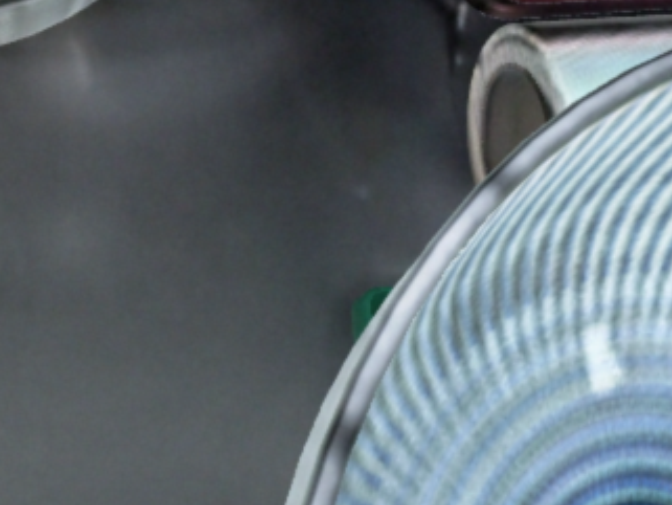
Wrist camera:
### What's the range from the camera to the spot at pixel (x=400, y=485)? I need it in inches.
5.8in.

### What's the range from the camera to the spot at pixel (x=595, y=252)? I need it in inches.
6.1in.

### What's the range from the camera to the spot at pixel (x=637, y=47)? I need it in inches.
10.8in.

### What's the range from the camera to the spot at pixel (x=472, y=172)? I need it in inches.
12.6in.

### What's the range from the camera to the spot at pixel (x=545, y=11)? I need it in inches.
12.2in.

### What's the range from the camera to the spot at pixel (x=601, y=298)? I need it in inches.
6.3in.

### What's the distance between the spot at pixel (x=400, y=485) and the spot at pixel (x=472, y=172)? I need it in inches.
7.4in.

